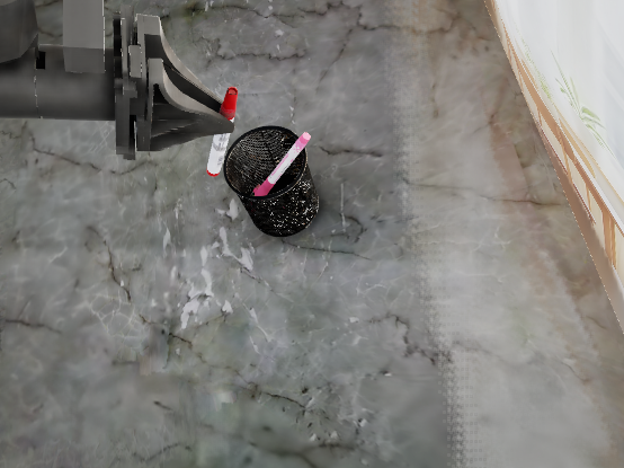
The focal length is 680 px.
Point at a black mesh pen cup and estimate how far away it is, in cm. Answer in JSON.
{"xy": [274, 224], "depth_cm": 75.5}
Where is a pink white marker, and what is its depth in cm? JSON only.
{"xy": [278, 170], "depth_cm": 73.6}
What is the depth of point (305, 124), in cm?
84.7
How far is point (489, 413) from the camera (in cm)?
66.0
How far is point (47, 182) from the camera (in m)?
0.873
